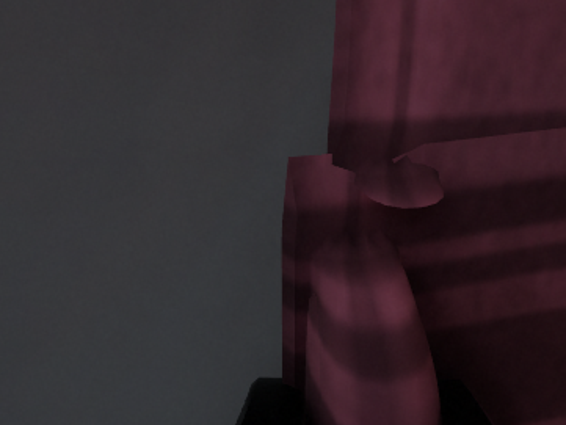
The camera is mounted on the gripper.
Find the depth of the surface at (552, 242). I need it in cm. It's roughly 10.7 cm from the lens.
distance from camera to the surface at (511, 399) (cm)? Depth: 11.9 cm.
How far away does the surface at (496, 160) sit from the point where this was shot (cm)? I'd say 10.1 cm.
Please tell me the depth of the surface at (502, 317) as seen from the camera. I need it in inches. 4.4 in.
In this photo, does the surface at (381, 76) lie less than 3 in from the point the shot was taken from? no
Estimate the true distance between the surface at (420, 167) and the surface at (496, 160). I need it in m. Roughly 0.010 m in a straight line.
